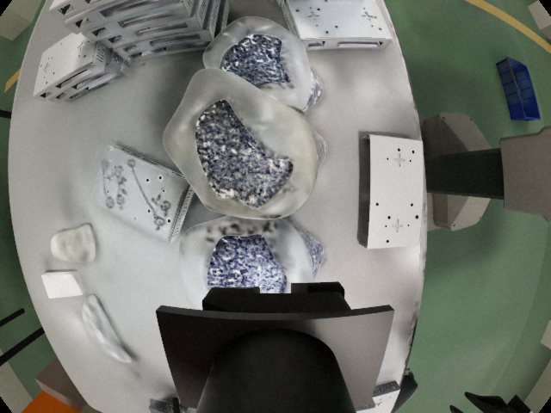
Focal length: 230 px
Depth-wise, how much farther is the spot at (x=152, y=213) than the spot at (x=236, y=90)? Give it in m. -> About 0.06 m further away.
Please estimate how far the spot at (x=244, y=261) lies from the spot at (x=185, y=317). Give it in m. -> Around 0.15 m, point to point.
More than 0.1 m between the camera and the white metal casing at (x=406, y=184)? (yes/no) -> Yes.
Depth estimate for the spot at (x=184, y=152), please. Give it in m. -> It's roughly 0.19 m from the lens.
Camera distance of the spot at (x=185, y=317)? Give it in m. -> 0.08 m or so.
How far back from the lens is the spot at (x=332, y=304)? Give it in m. -> 0.10 m, roughly.
What depth does the camera see the spot at (x=275, y=35) at? Give it in m. -> I'd say 0.22 m.
